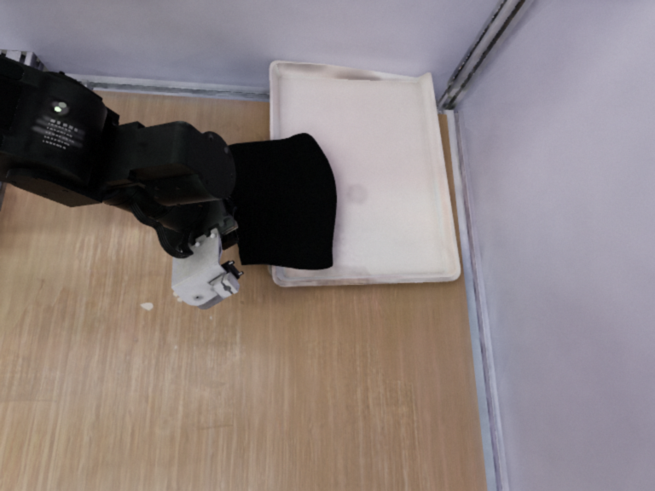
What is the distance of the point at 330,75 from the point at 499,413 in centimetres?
62.3

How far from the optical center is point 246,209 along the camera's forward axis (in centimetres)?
52.4

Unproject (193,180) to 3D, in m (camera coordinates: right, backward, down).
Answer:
(-0.106, -0.291, -0.051)

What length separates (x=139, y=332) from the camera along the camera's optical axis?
518 mm

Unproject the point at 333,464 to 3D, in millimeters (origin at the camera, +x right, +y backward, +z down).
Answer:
(9, -503, 299)

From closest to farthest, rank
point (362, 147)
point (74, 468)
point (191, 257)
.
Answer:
point (191, 257) → point (74, 468) → point (362, 147)

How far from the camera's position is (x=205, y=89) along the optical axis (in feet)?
2.21

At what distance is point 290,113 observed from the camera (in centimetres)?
63.7

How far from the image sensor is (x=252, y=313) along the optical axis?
54.3cm

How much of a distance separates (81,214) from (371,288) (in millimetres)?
452

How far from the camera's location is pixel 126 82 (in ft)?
2.15

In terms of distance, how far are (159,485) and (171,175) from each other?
41.7 centimetres

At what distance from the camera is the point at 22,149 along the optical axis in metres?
0.24

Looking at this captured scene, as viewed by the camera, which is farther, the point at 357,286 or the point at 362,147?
the point at 362,147

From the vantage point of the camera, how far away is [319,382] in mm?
529

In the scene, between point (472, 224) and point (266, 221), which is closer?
point (266, 221)

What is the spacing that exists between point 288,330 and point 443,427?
26.4 cm

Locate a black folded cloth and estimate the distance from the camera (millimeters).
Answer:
(269, 208), 537 millimeters
